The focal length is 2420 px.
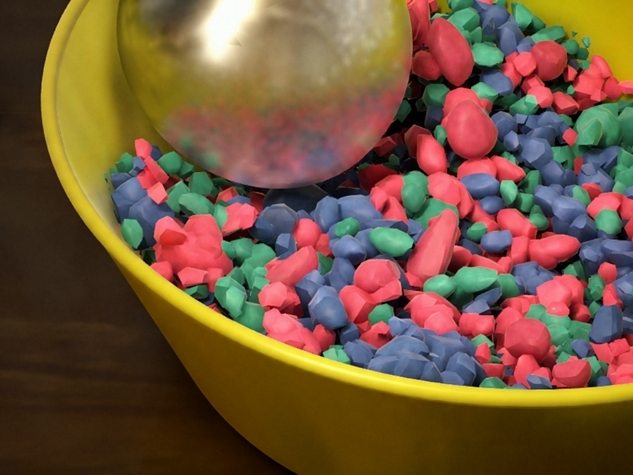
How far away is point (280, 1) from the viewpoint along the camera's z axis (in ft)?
1.57

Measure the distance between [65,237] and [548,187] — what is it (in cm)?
10.7

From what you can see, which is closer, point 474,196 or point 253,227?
point 253,227

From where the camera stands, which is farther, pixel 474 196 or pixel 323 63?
pixel 474 196

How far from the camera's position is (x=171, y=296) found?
0.42 metres

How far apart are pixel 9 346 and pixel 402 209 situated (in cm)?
8.8

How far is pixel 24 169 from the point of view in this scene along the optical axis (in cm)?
55.3

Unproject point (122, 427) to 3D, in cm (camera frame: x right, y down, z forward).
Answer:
(-4.0, 3.9, 49.1)

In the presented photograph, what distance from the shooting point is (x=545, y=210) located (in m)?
0.52

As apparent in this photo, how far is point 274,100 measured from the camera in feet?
1.57

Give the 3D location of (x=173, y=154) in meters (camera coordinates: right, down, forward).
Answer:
(-0.029, -0.017, 0.491)

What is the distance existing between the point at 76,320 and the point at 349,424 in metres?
0.10

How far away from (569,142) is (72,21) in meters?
0.12

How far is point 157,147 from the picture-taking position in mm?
505

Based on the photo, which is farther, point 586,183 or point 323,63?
point 586,183

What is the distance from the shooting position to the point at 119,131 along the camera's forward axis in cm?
49.6

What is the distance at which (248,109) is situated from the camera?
48.1cm
